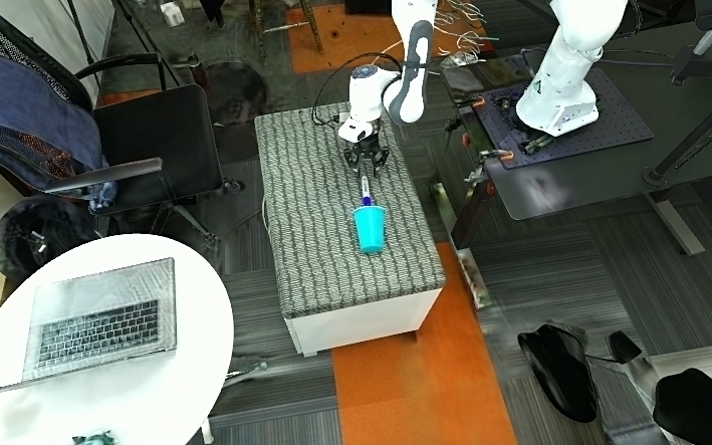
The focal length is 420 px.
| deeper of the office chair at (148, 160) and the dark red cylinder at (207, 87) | The dark red cylinder. |
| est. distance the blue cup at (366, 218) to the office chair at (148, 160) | 0.71 m. |
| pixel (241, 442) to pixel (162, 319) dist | 0.78 m. |
